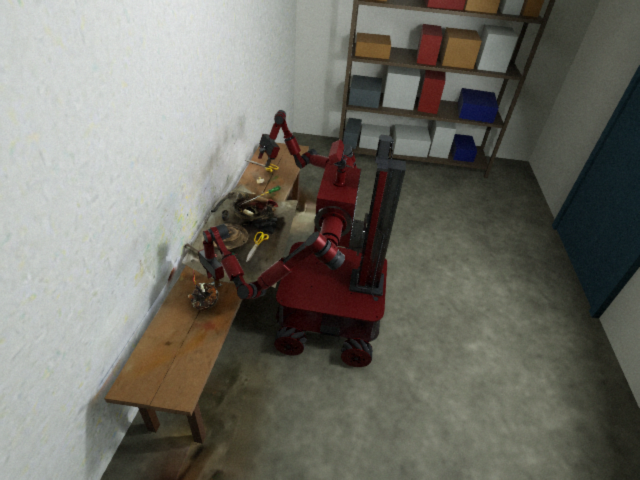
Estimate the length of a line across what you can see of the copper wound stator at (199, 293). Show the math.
Real span ≈ 11.4 cm
Endpoints: (192, 303), (206, 284)
Span in pixels = √((206 − 192)² + (303 − 284)²) = 24 px
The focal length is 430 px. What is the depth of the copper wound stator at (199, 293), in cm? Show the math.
Distance = focal length × real span ÷ span in pixels = 430 × 11.4 ÷ 24 = 204.2 cm
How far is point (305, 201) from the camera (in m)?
3.622
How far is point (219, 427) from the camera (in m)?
2.166
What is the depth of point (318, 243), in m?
1.795
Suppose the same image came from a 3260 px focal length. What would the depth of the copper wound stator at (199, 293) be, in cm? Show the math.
Distance = focal length × real span ÷ span in pixels = 3260 × 11.4 ÷ 24 = 1548.5 cm
